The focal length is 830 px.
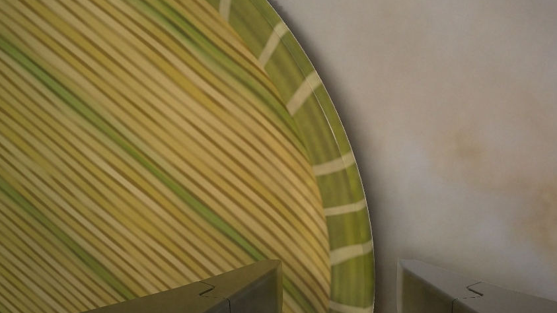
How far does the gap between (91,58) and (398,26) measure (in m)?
0.079

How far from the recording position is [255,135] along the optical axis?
0.193 meters

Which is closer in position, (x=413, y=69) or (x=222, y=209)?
(x=413, y=69)

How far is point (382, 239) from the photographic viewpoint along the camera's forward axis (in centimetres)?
19.8

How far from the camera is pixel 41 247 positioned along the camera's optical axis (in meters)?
0.240

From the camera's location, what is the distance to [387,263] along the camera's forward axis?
199mm

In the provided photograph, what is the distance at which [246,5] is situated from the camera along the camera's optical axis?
0.570 ft

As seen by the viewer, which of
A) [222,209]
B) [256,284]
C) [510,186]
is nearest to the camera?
[256,284]

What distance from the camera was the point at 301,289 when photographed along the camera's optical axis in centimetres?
20.0

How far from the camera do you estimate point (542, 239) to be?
17.9cm

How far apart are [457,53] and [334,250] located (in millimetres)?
51

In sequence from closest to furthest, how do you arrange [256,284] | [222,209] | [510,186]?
[256,284] < [510,186] < [222,209]

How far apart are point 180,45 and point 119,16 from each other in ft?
0.058

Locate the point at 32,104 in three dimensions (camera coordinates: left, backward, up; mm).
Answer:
(65, -224, 14)

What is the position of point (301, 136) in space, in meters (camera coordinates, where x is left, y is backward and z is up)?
(-0.005, -0.182, 0.004)

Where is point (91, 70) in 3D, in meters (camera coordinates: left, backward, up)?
(0.047, -0.211, 0.022)

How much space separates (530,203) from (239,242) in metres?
0.072

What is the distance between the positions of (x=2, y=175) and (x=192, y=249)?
62 millimetres

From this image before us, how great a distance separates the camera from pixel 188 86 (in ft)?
0.652

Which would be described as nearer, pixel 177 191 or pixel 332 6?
pixel 332 6

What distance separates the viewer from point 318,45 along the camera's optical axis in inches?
7.44

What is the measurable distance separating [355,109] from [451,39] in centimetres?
2.8
